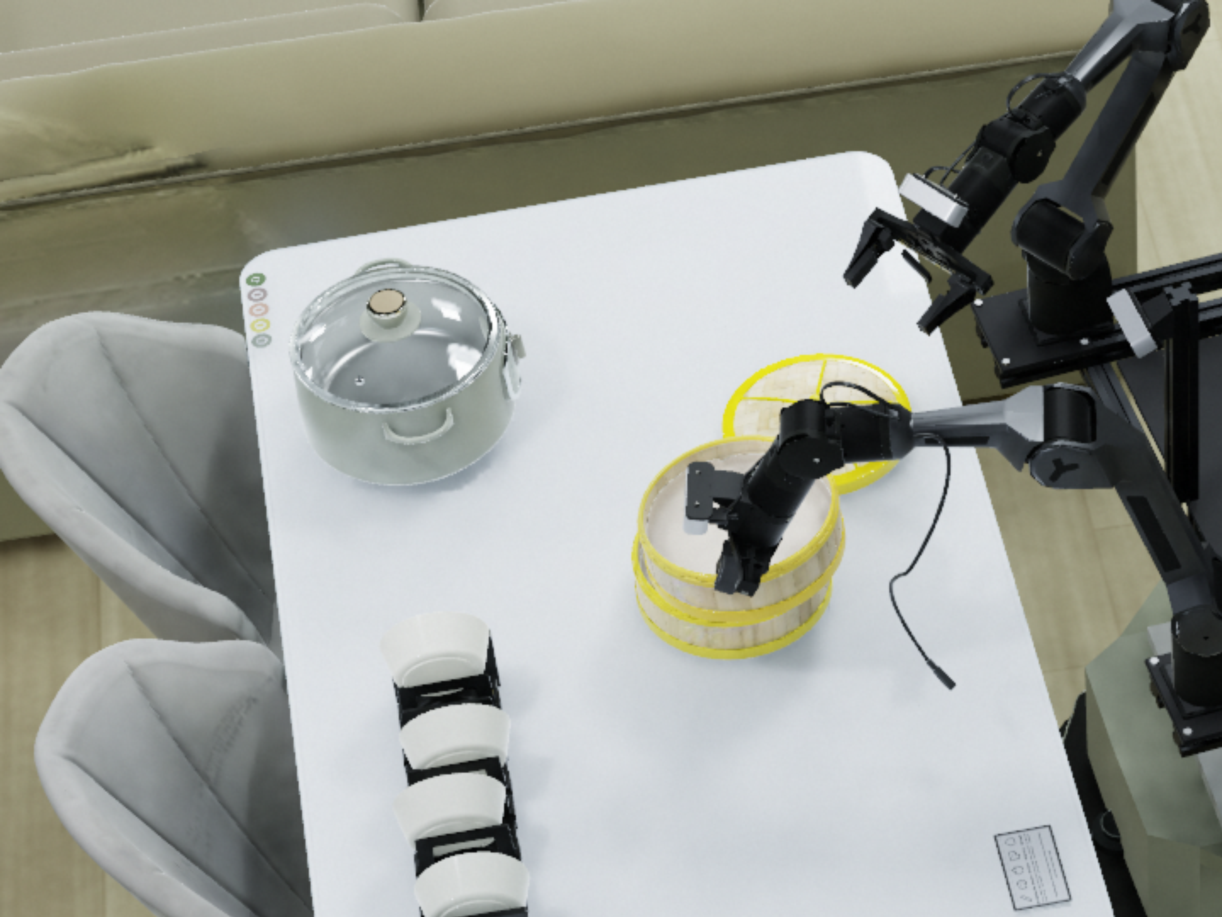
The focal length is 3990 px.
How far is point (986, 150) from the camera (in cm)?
431.8
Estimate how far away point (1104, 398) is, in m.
4.56
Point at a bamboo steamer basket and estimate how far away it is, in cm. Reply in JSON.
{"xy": [684, 586], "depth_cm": 413.1}
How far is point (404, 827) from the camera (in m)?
4.01
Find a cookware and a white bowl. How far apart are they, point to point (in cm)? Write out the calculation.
Cookware: at (442, 342), depth ≈ 439.5 cm
White bowl: at (460, 744), depth ≈ 404.8 cm
Gap in the image plane ≈ 42.5 cm
Depth gap = 439.5 - 404.8 = 34.7 cm
Distance = √(gap in the image plane² + depth gap²) = √(42.5² + 34.7²) = 54.9 cm
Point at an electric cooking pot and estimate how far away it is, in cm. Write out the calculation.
Position in the image: (357, 435)
Edges: (311, 446), (519, 368)
Apparent span = √((519 - 311)² + (446 - 368)²) = 222 px
Actual span ≈ 24.6 cm
Distance = focal length × actual span / apparent span = 3990 × 24.6 / 222 = 442.1 cm
